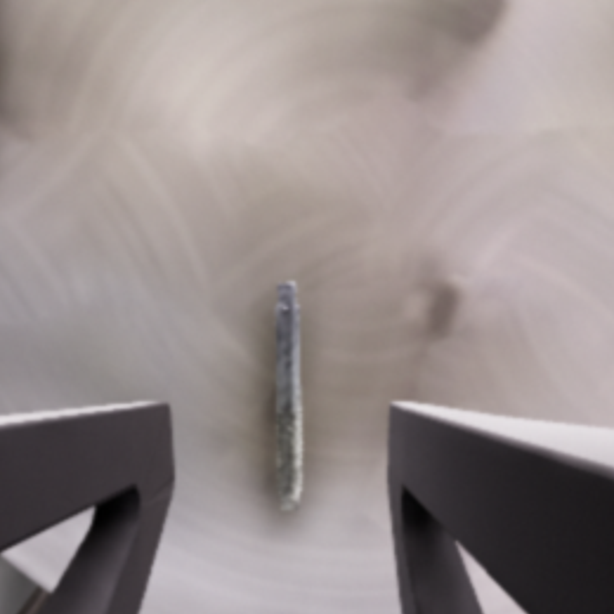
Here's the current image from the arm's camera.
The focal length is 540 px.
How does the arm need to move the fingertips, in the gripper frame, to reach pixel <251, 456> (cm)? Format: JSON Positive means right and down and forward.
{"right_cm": -1.0, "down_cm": 2.3, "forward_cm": 3.7}

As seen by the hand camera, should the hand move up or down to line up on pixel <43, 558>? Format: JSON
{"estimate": "down"}

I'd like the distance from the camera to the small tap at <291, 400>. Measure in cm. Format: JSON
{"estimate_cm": 11.4}

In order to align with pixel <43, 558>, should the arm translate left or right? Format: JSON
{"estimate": "left"}

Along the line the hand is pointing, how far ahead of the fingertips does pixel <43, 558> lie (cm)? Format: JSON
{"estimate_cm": 3.6}

